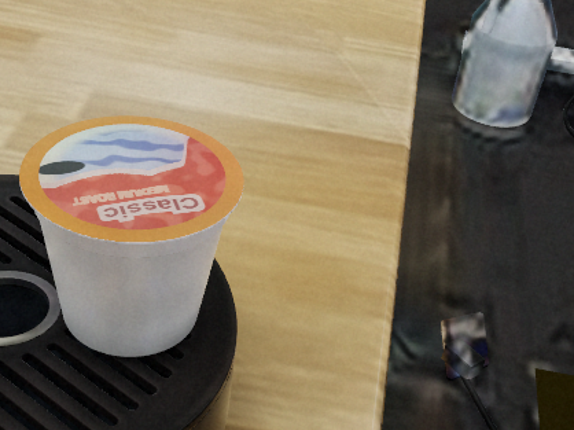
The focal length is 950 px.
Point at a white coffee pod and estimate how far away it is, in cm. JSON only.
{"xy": [92, 187], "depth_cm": 21.3}
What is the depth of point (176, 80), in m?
0.40
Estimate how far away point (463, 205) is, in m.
1.68
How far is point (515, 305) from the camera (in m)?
1.48
